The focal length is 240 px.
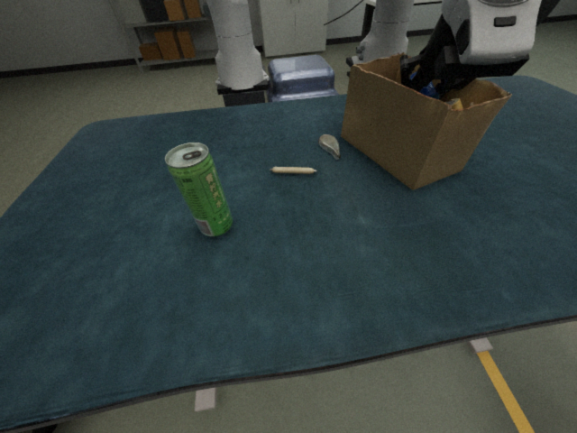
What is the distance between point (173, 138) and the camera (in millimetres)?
620

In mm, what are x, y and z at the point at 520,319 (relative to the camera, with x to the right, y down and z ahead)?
(283, 126, 290)

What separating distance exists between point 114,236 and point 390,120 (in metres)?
0.525

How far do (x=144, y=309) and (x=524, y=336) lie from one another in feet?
4.380

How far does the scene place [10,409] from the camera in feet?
0.833

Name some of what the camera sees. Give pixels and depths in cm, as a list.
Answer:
- cardboard box (422, 137): 38.4 cm
- cream rod (281, 170): 49.2 cm
- green can (189, 156): 30.9 cm

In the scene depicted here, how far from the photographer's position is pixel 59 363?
0.924ft

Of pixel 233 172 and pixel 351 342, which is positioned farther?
pixel 233 172

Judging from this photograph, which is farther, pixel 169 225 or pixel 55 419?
pixel 169 225

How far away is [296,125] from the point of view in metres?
0.634

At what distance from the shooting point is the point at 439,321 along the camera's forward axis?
293mm

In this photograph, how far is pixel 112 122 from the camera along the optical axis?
0.699 meters

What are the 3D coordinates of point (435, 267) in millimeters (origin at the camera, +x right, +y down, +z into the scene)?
(212, 73, 341)

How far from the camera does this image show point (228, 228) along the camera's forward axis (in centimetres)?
39.5

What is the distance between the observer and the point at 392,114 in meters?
0.419

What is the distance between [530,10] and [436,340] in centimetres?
37.1

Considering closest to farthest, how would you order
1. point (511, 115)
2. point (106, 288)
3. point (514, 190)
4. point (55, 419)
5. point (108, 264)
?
point (55, 419)
point (106, 288)
point (108, 264)
point (514, 190)
point (511, 115)

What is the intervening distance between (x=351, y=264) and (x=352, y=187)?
0.173m
